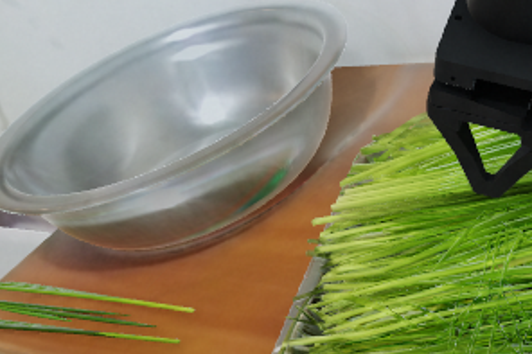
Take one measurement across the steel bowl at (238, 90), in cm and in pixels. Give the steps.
True span ≈ 27.9 cm
Edge pixels: (20, 213), (343, 52)
Span in pixels = sqrt((343 - 20)^2 + (213 - 52)^2) = 361 px
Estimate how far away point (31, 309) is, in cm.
78.1
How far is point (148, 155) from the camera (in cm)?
95.9
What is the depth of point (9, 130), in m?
0.881
